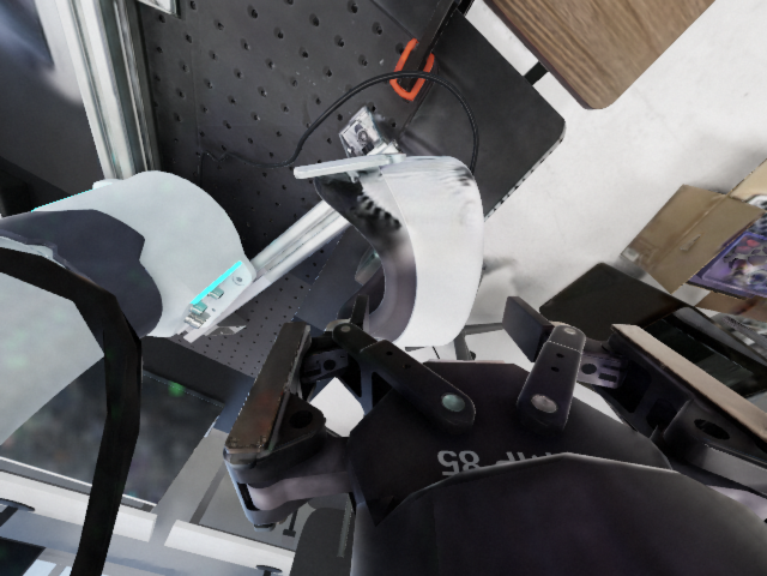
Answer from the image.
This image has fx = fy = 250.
- how much further forward from fingertips to the spot at pixel column 585, row 105
Report lengths in centimetres. A rough figure will do.
- 16 cm
- What distance lies between the spot at pixel column 441, row 288 and the tips of the gripper, in centimetres? A rough figure will do.
- 2 cm
- left/right + up/down from the gripper's centerline to the spot at pixel column 585, row 105
Report lengths in centimetres. A rough figure will do.
- right: 17 cm; up: 14 cm
- State the gripper-frame displacement from the fingertips to the spot at pixel column 629, row 78. Report lengths in centimetres. A rough figure will do.
- right: 19 cm; up: 16 cm; forward: 14 cm
